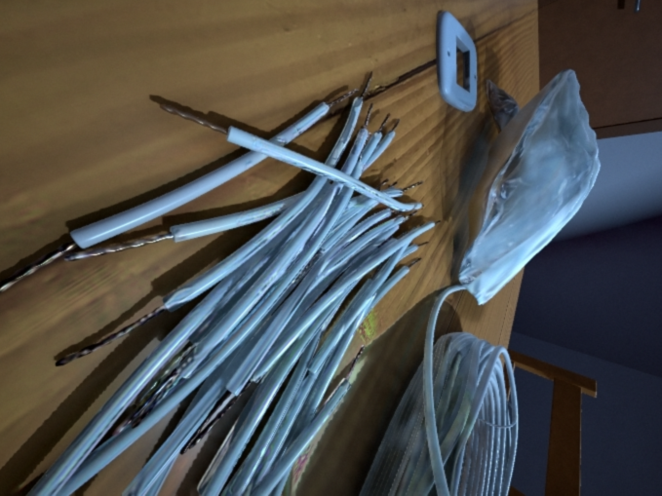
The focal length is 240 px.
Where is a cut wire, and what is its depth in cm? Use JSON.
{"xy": [249, 142], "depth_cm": 6.8}
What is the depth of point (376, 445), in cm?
13.8
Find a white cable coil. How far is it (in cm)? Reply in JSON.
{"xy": [434, 456], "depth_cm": 9.9}
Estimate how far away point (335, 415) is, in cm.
11.2
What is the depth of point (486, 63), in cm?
26.6
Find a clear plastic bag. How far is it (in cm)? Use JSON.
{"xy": [540, 158], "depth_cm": 16.6}
